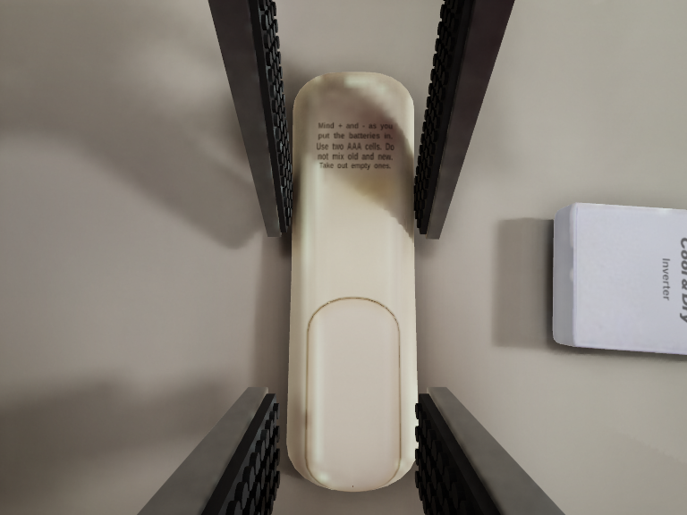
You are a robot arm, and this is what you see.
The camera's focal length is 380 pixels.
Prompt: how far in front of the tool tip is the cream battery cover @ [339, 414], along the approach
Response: 1.5 inches.

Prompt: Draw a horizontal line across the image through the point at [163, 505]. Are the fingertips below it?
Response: No.

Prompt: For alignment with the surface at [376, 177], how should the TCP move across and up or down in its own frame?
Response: Right by 0.4 inches / up by 2.6 inches.

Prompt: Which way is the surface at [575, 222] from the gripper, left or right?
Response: Right.

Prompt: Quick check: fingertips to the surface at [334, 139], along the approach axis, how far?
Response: 2.1 inches.

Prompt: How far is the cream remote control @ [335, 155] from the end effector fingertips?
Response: 3.6 inches.

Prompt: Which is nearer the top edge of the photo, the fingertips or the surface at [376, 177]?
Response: The surface at [376, 177].

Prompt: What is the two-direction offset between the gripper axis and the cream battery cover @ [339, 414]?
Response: Left by 0.1 inches / down by 0.4 inches.

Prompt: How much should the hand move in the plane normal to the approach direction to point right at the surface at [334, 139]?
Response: Left by 0.2 inches / up by 3.1 inches.

